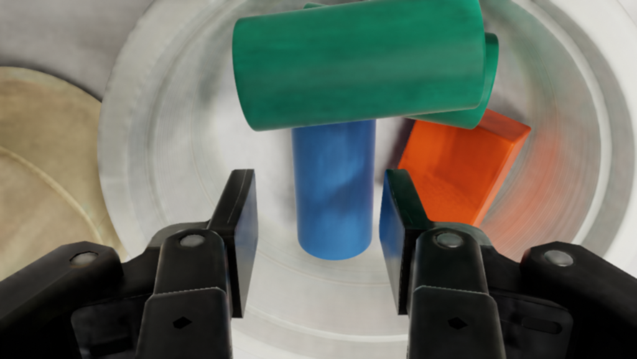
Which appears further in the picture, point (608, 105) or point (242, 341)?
point (242, 341)

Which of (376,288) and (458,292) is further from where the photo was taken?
(376,288)

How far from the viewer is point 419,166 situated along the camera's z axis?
178 millimetres

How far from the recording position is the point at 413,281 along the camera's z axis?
0.084 metres

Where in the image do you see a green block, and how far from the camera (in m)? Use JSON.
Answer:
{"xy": [297, 62], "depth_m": 0.120}

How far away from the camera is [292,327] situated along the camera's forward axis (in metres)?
0.187

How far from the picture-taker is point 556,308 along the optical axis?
0.087 m

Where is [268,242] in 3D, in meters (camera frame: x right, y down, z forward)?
(-0.020, 0.025, 0.202)

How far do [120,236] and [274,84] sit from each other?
0.238 ft

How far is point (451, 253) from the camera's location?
3.57 inches

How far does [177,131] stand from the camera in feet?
0.522

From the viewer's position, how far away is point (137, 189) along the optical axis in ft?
0.489

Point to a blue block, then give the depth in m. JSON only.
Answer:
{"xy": [321, 176], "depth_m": 0.171}

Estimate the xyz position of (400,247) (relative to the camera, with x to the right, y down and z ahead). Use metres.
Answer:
(0.018, 0.015, 0.109)

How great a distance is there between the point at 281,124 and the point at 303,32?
0.079ft

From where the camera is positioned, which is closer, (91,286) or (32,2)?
(91,286)

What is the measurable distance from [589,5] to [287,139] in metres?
0.118

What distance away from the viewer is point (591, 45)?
0.114 m
